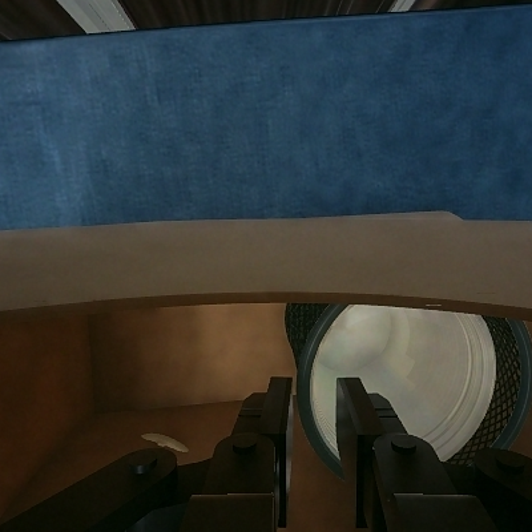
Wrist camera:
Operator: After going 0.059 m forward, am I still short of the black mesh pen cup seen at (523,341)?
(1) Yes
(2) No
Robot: (2) No
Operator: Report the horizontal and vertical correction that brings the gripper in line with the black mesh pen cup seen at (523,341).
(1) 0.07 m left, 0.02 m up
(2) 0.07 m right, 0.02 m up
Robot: (2) 0.07 m right, 0.02 m up
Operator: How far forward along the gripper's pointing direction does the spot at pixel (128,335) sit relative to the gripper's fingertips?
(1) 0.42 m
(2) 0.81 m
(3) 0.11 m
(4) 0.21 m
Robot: (3) 0.11 m
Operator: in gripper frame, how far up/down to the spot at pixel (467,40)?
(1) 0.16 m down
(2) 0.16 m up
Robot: (2) 0.16 m up
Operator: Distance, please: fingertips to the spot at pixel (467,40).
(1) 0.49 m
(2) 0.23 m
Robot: (2) 0.23 m
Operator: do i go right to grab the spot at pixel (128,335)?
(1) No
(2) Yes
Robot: (1) No
